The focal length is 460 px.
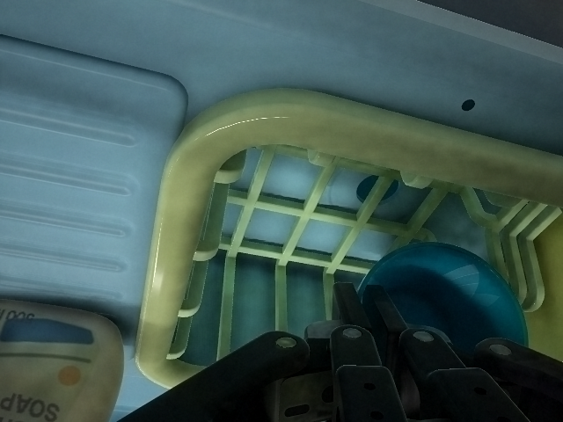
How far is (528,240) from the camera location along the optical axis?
186mm

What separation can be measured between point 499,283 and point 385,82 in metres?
0.100

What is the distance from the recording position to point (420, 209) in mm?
201

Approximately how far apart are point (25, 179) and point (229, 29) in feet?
0.202

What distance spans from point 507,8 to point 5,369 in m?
0.216

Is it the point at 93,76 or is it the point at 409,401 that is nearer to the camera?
the point at 93,76

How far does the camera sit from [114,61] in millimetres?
91

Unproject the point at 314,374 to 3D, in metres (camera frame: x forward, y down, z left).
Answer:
(0.115, 0.041, -0.008)

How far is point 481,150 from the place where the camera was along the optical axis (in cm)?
10.0

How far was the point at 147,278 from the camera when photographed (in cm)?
13.1

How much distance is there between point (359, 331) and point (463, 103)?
0.206ft

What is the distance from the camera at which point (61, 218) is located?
0.121 metres

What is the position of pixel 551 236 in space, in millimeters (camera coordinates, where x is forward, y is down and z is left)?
(185, 10, -108)

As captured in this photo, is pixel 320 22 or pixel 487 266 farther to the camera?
pixel 487 266

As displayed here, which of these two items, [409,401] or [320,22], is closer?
[320,22]

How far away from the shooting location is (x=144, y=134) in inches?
3.97

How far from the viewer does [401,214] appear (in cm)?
21.0
